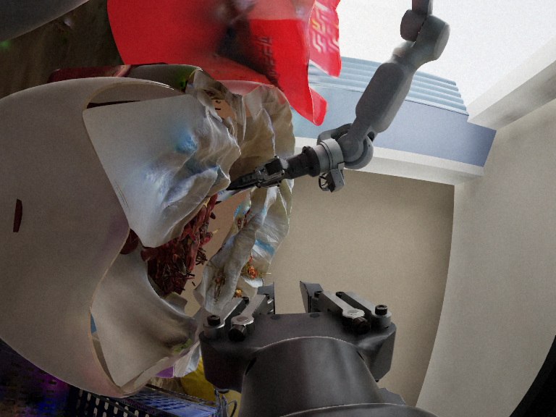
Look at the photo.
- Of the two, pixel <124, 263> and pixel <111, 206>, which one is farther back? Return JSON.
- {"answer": "pixel <124, 263>"}
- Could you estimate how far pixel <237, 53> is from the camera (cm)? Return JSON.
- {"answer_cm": 62.8}
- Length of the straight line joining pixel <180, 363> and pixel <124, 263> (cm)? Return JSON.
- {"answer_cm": 14.5}
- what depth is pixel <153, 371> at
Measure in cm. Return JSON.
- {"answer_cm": 16.6}
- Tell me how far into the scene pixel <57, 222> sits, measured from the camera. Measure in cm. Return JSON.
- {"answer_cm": 17.8}
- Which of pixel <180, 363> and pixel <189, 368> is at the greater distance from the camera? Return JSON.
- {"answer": "pixel <189, 368>"}
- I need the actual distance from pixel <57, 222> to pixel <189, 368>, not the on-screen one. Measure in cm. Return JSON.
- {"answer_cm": 31.0}
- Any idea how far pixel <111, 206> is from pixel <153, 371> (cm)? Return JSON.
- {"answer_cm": 12.6}
